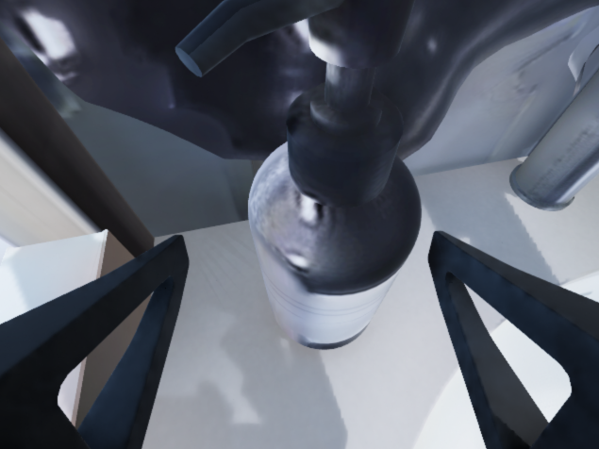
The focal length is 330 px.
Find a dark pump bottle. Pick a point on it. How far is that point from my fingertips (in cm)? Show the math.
Where the fingertips would meet: pixel (309, 247), depth ≈ 12.0 cm
Dark pump bottle: pixel (299, 241), depth ≈ 9.3 cm
Forward = object depth - fingertip depth = 9.3 - 12.0 = -2.7 cm
Right of the fingertips ≈ -0.3 cm
Down from the fingertips ≈ -0.7 cm
Distance = sqrt(forward^2 + right^2 + down^2) = sqrt((-2.7)^2 + (-0.3)^2 + (-0.7)^2) = 2.8 cm
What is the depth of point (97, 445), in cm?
8.1
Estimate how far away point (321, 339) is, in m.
0.151
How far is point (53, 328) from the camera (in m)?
0.060
